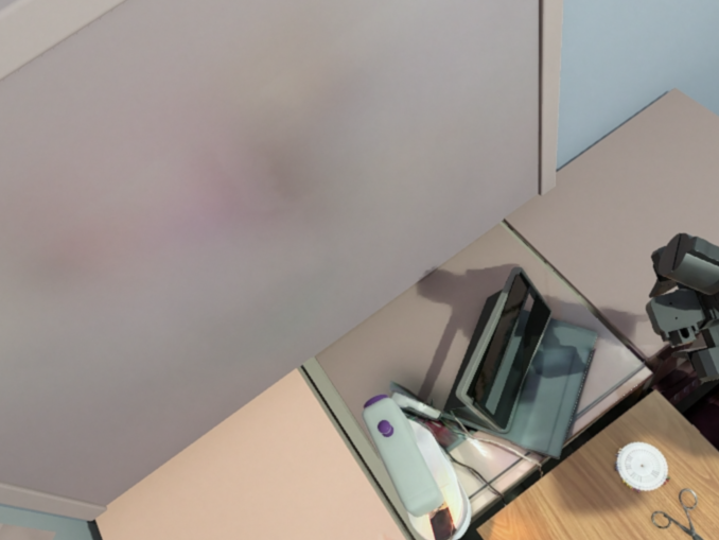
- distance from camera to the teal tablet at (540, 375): 113.0 cm.
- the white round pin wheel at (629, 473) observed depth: 101.5 cm.
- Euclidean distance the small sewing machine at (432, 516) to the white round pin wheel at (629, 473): 32.8 cm.
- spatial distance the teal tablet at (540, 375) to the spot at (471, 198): 34.9 cm.
